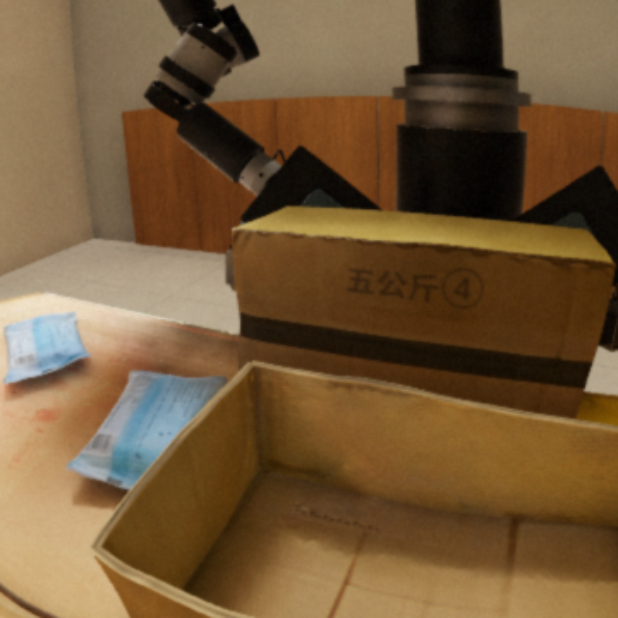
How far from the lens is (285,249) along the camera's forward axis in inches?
11.03

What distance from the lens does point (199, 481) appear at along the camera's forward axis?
0.20 meters

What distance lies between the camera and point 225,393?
21.6cm

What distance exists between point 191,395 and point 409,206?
32.6 centimetres

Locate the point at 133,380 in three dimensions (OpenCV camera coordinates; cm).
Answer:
(-12.8, 5.4, 33.1)

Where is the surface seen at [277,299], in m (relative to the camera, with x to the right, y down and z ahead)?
(-0.020, -0.006, 0.295)

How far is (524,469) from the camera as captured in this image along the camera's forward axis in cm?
21.3

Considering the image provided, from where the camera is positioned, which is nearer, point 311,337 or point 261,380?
point 261,380

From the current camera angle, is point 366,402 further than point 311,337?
No

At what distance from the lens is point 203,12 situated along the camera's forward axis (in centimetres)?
62.0

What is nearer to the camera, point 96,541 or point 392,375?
point 96,541

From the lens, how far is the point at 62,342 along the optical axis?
386mm

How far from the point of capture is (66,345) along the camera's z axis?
14.89 inches

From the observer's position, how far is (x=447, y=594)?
0.19m

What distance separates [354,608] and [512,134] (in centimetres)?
44.8

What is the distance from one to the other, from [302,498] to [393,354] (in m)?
0.10
